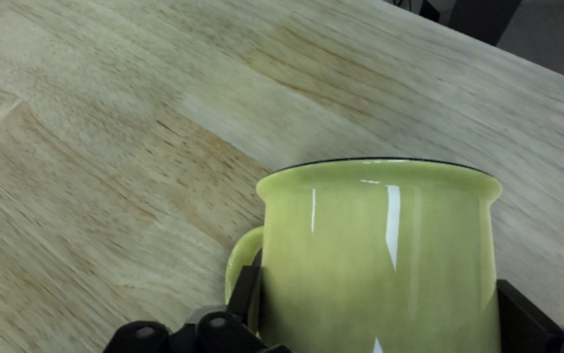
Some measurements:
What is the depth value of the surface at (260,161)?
It's about 22.9 cm away.
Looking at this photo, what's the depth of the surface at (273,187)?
The surface at (273,187) sits about 14.3 cm away.
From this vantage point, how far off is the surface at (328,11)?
26.0 cm.
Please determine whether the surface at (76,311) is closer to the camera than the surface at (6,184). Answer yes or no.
yes
